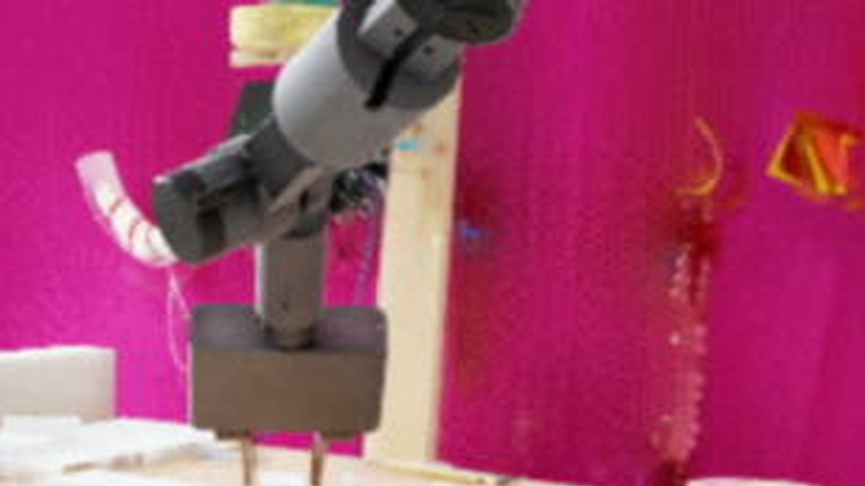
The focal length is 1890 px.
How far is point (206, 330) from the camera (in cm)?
130.2
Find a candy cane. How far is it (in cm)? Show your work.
Location: (113, 200)
Endpoints: (85, 157), (155, 266)
Apparent size = sqrt((155 - 85)^2 + (266 - 157)^2) = 130 px
Real size ≈ 13.4 cm
Depth = focal length * real size / apparent size = 1890 * 13.4 / 130 = 194.8 cm
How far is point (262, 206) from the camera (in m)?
1.154
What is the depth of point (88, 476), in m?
1.425
